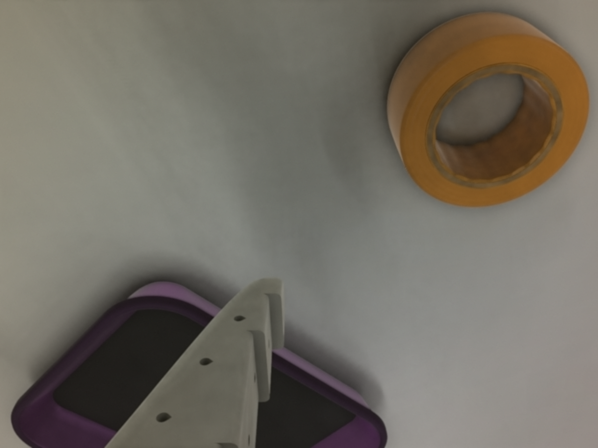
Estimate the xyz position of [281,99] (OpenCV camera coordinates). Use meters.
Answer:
(-0.004, -0.031, 0.135)

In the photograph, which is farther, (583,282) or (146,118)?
(583,282)

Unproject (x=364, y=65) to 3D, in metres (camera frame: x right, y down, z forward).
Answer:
(0.016, -0.038, 0.131)

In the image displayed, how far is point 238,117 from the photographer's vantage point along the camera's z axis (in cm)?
13.7

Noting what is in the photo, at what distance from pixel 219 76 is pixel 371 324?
0.310 ft

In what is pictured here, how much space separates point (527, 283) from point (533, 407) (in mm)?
66

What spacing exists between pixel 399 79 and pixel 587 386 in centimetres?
14.7

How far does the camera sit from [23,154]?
0.462 feet

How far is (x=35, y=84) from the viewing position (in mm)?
130

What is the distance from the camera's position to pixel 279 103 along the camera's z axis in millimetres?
135

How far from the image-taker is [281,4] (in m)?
0.12

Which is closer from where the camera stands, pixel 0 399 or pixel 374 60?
pixel 374 60

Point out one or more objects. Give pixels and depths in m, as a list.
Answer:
- orange tape roll (525, 157): 0.129 m

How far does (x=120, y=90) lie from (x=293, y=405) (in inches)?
4.79

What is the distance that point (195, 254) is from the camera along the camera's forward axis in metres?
0.16

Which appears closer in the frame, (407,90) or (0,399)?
(407,90)

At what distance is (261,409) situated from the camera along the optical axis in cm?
19.5

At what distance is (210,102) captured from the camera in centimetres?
13.5
